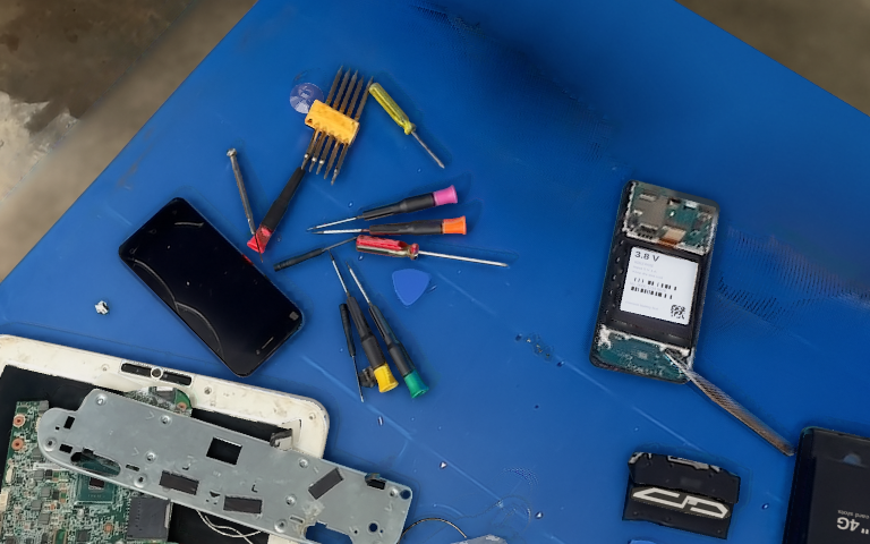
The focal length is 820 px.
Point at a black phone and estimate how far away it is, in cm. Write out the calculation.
Location: (188, 257)
Edges: (147, 221), (277, 351)
Size in pixels = √((277 - 147)² + (351 - 221)²) = 184 px
Physical size ≈ 15.1 cm
Depth = focal length · physical size / size in pixels = 820 · 15.1 / 184 = 67.3 cm
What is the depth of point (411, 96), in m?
0.709
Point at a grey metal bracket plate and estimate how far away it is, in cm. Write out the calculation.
Location: (135, 431)
Edges: (40, 418), (403, 527)
Size in pixels = √((403 - 40)² + (527 - 418)²) = 379 px
Physical size ≈ 27.2 cm
Depth = focal length · physical size / size in pixels = 820 · 27.2 / 379 = 58.8 cm
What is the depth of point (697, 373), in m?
0.643
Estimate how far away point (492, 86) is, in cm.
71.5
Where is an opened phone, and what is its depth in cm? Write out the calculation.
Location: (674, 270)
Edges: (638, 376), (674, 190)
Size in pixels = √((674 - 638)² + (376 - 190)²) = 189 px
Physical size ≈ 16.0 cm
Depth = focal length · physical size / size in pixels = 820 · 16.0 / 189 = 69.4 cm
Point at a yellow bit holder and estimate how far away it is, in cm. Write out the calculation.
Location: (325, 125)
Edges: (309, 110), (357, 132)
Size in pixels = √((357 - 309)² + (132 - 110)²) = 53 px
Physical size ≈ 4.4 cm
Depth = focal length · physical size / size in pixels = 820 · 4.4 / 53 = 68.1 cm
